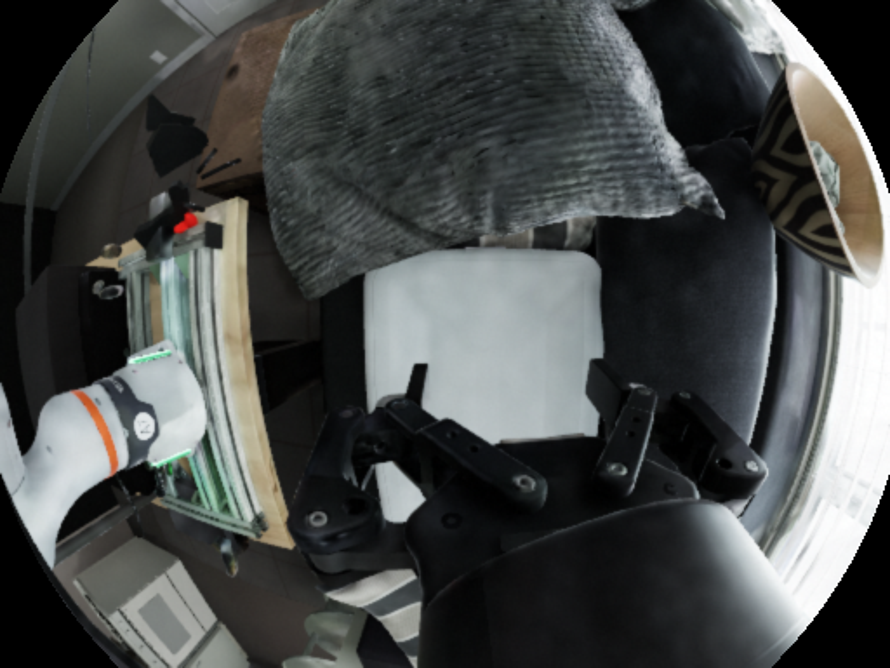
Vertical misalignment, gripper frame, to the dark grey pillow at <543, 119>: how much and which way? up 17.7 cm
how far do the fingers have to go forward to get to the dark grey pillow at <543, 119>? around 12.2 cm
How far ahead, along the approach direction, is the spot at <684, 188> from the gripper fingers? around 9.9 cm
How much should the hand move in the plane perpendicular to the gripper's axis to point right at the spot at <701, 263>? right 31.2 cm, up 5.6 cm
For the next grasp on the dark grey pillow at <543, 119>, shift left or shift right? right
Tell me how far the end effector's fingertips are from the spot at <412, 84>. around 32.5 cm
